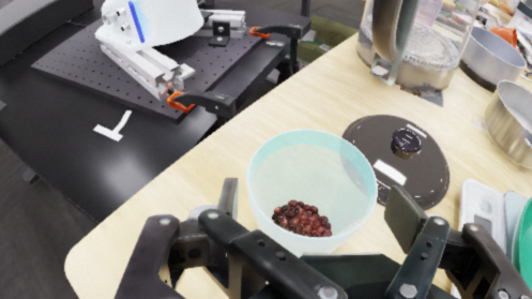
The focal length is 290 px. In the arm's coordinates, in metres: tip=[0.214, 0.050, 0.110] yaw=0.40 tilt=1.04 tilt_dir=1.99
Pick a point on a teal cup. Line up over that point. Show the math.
Teal cup: at (342, 190)
Where the gripper would land: (300, 227)
Gap right in the image ≈ 0.026 m
Gap up in the image ≈ 0.014 m
Image right, in the arm's axes = (cos(yaw), sin(yaw)) = (cos(0.40), sin(0.40)) = (0.921, 0.389)
Image up, in the arm's axes = (-sin(yaw), cos(yaw)) = (-0.389, 0.921)
Move = gap right × image right + gap up × image up = 0.026 × (0.921, 0.389) + 0.014 × (-0.389, 0.921) = (0.018, 0.023) m
Target = tip + move = (0.214, 0.050) + (0.018, 0.023) = (0.232, 0.073) m
Distance to move = √(0.018² + 0.023²) = 0.029 m
Lined up before the move (within 0.02 m)? 0.029 ≥ 0.02, so no
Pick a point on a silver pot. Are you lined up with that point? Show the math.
Silver pot: at (530, 119)
Where the gripper would land: (300, 227)
Gap right in the image ≈ 0.367 m
Gap up in the image ≈ 0.156 m
Image right, in the arm's axes = (cos(yaw), sin(yaw)) = (cos(0.40), sin(0.40)) = (0.921, 0.389)
Image up, in the arm's axes = (-sin(yaw), cos(yaw)) = (-0.389, 0.921)
Move = gap right × image right + gap up × image up = 0.367 × (0.921, 0.389) + 0.156 × (-0.389, 0.921) = (0.277, 0.286) m
Target = tip + move = (0.214, 0.050) + (0.277, 0.286) = (0.491, 0.336) m
Distance to move = √(0.277² + 0.286²) = 0.398 m
Lined up (within 0.02 m)? 0.398 ≥ 0.02, so no
